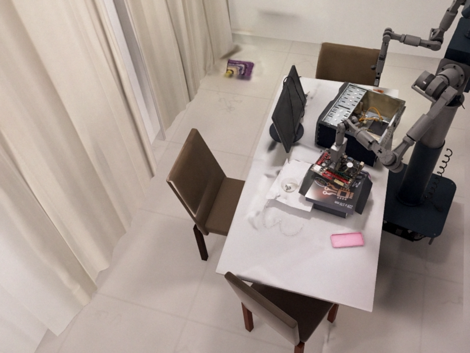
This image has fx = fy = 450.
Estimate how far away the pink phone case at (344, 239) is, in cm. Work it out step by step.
True size ≈ 16.4 cm
Edge pixels: (331, 241), (362, 238)
Apparent size = √((362 - 331)² + (241 - 238)²) = 31 px
Distance from the camera = focal length · true size / apparent size = 450 · 16.4 / 31 = 238.1 cm
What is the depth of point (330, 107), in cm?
273.1
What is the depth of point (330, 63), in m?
3.212
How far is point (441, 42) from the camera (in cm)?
267.1
